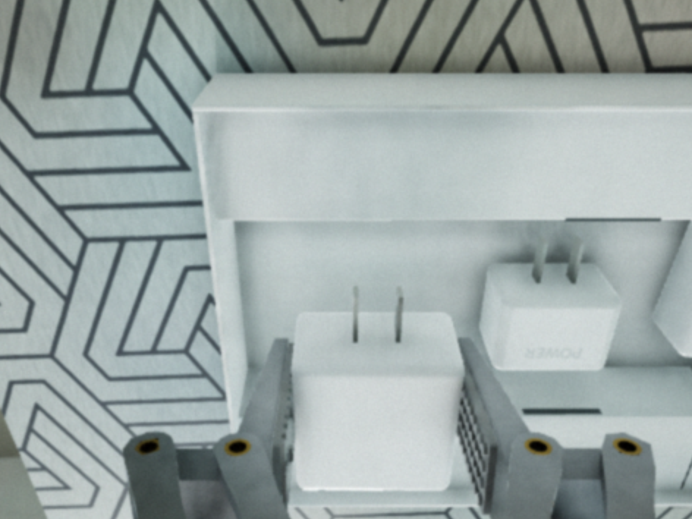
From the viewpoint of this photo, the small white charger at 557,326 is 21.2 cm away.
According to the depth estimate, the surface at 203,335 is 25.0 cm from the camera.
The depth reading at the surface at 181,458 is 14.0 cm.
